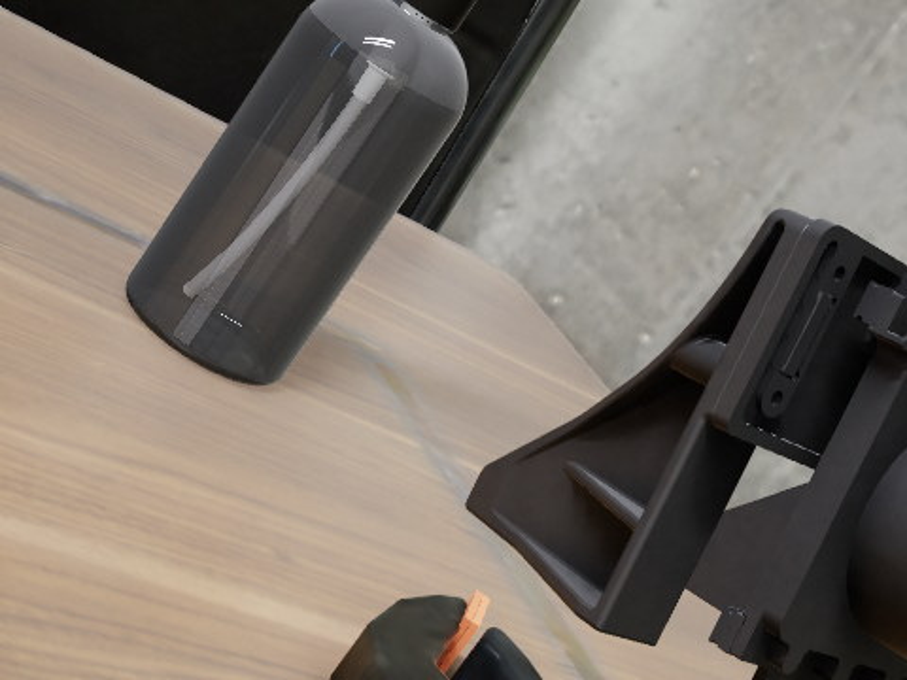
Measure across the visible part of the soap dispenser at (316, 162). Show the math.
Real span ≈ 15.0 cm
Edges: (187, 356), (417, 11)
Span in pixels = √((417 - 187)² + (356 - 11)²) = 415 px
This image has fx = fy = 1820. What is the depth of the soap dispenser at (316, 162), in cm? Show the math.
Distance = focal length × real span / span in pixels = 1820 × 15.0 / 415 = 65.8 cm
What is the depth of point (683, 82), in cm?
110.5
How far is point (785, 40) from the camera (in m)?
1.05
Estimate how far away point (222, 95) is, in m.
1.05
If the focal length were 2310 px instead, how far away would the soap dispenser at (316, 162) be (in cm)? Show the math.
Distance = focal length × real span / span in pixels = 2310 × 15.0 / 415 = 83.5 cm
